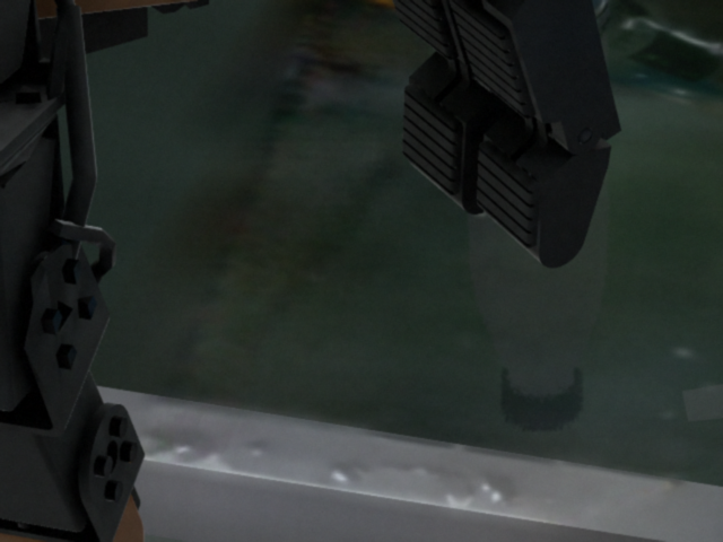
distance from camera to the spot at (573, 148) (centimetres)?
52.2 centimetres.

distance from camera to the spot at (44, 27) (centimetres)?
50.1 centimetres.

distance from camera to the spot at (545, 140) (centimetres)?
52.9 centimetres.

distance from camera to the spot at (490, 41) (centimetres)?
50.2 centimetres.

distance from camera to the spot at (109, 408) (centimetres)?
42.3 centimetres.

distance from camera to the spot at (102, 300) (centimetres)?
40.5 centimetres.

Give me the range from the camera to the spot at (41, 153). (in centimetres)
38.3 centimetres.

